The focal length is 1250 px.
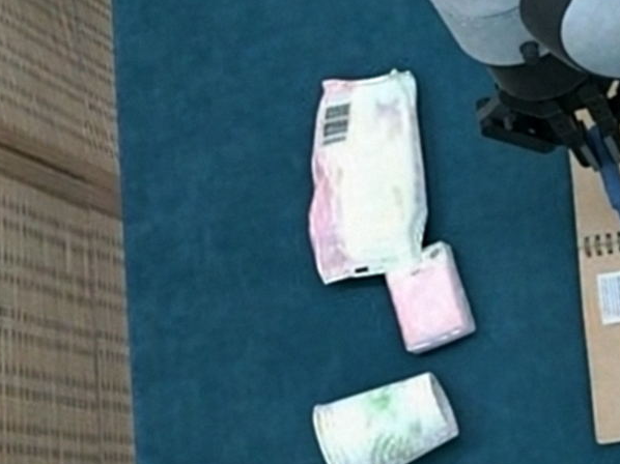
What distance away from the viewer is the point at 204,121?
1131 mm

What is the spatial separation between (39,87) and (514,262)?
0.825 meters

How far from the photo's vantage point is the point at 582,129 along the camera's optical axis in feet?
2.780

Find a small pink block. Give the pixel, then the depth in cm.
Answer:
(424, 316), 97.2 cm

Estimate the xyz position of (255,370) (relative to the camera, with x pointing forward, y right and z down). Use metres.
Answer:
(1.052, -0.045, 0.116)

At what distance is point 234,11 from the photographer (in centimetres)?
114.3

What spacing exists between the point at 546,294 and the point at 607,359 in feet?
0.235

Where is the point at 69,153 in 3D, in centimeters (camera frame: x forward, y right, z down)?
(160.1, -29.8, -9.7)

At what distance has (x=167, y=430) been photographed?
1076 mm

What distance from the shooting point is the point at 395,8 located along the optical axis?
1073mm

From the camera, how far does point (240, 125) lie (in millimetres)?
1114

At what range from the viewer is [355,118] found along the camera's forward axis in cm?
103.1

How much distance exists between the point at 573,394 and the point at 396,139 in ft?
0.822

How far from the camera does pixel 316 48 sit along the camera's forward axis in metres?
1.098

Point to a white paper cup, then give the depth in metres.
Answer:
[353, 445], 0.928 metres
